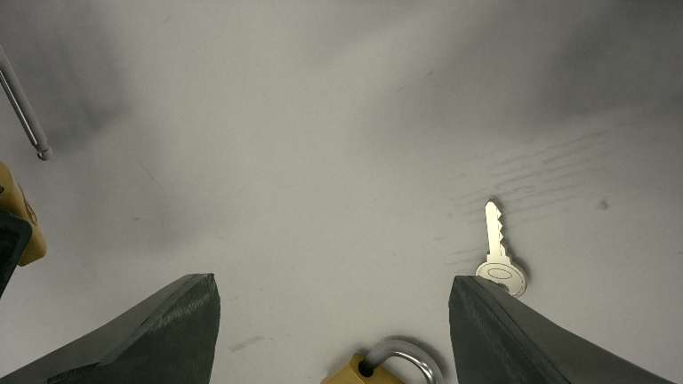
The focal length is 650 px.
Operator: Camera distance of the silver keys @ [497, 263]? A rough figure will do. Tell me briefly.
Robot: Approximately 8 inches.
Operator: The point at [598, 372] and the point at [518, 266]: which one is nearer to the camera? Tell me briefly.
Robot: Looks like the point at [598, 372].
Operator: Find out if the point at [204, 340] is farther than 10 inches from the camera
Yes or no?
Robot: No.
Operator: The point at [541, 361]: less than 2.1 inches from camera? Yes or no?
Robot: No.
